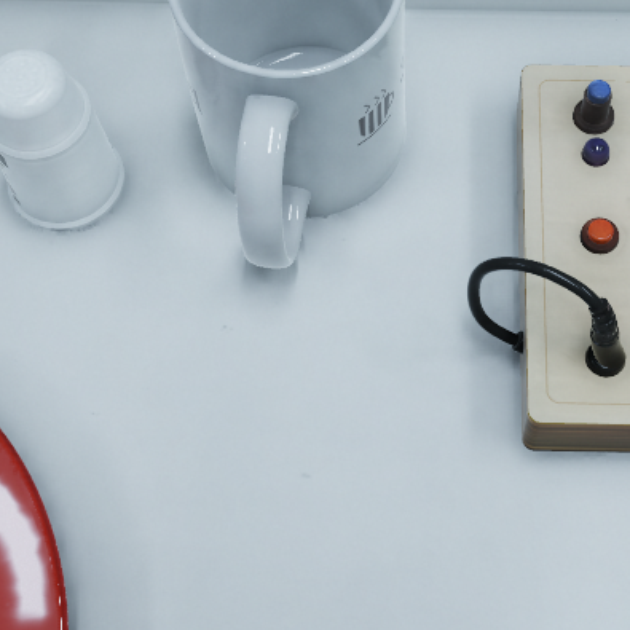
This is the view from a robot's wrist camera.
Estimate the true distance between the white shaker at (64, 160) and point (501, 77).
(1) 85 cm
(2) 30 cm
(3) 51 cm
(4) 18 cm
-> (4)
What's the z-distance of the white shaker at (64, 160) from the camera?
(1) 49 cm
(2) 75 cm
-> (1)
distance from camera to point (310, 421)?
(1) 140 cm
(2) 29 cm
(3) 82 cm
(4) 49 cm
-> (4)
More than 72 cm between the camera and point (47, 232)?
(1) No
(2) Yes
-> (1)
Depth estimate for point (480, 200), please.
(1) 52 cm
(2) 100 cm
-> (1)
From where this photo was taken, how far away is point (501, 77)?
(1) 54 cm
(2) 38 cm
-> (1)
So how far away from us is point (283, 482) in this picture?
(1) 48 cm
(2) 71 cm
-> (1)
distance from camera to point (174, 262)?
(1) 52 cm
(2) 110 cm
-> (1)
